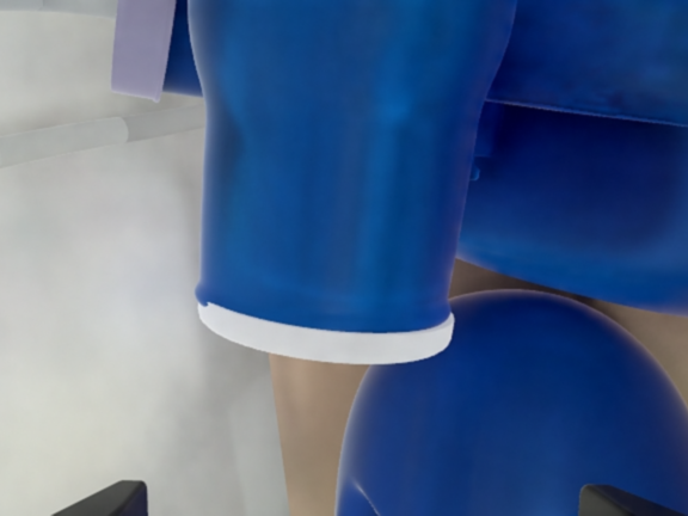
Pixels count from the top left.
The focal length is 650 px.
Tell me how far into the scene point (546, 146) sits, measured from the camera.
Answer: roughly 18.9 cm
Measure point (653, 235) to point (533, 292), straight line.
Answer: roughly 7.7 cm
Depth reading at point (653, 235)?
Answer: roughly 18.3 cm
